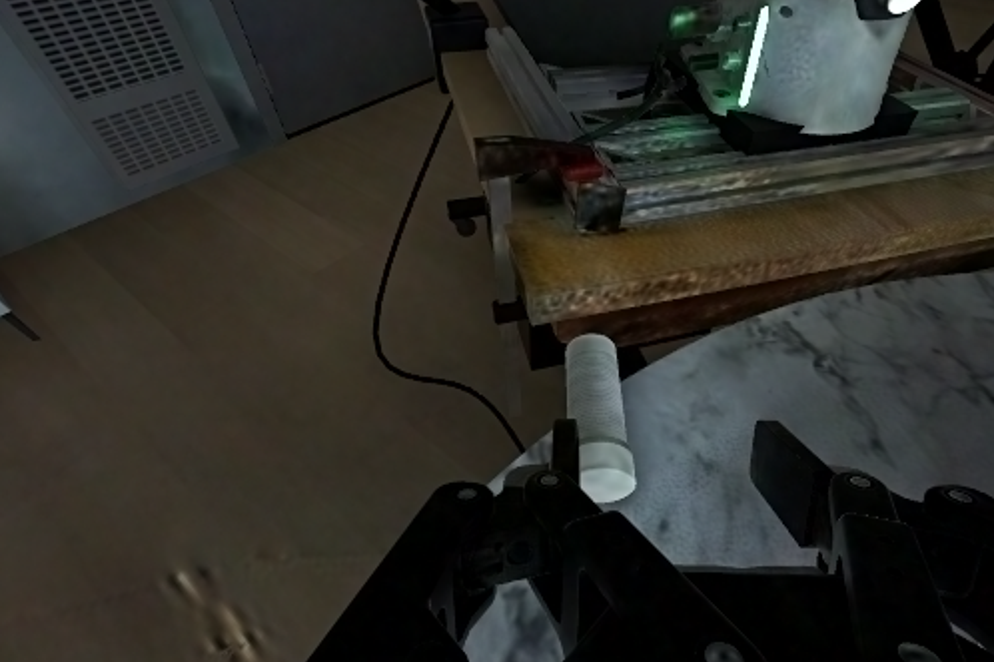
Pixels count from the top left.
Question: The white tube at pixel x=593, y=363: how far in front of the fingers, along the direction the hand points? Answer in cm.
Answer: Approx. 10 cm.

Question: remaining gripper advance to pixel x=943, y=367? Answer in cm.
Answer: Estimated 13 cm.

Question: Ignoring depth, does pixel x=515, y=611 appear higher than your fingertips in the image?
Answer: No.

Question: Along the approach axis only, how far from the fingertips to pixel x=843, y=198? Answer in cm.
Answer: 34 cm along the approach axis.

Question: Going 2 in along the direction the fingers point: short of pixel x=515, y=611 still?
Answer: No

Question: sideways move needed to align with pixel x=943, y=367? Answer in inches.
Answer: Maybe 8 in to the right.

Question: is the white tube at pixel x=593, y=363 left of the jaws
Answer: Yes

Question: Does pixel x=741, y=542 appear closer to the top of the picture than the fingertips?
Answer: No.

